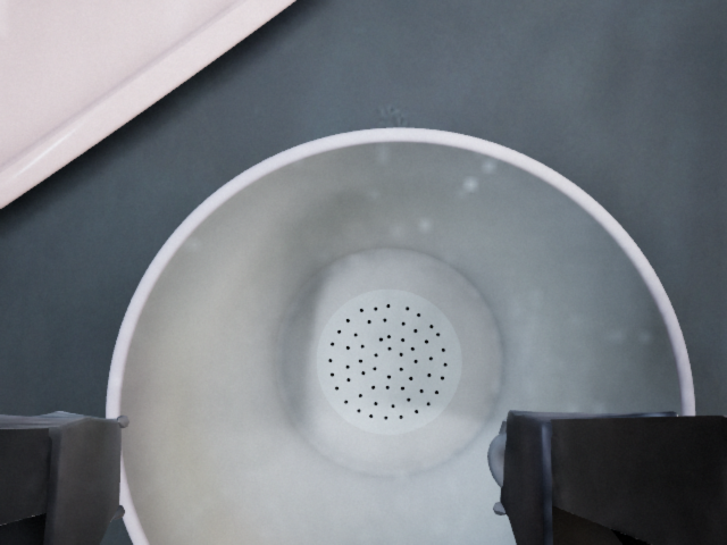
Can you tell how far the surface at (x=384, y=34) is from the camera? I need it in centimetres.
~28.6 centimetres
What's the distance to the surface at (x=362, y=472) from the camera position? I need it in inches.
~11.1 inches
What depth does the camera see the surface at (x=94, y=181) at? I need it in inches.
~11.3 inches
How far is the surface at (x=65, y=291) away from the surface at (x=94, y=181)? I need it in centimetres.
~3.8 centimetres
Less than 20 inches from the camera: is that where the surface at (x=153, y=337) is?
Yes
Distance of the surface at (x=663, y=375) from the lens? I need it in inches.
~7.3 inches
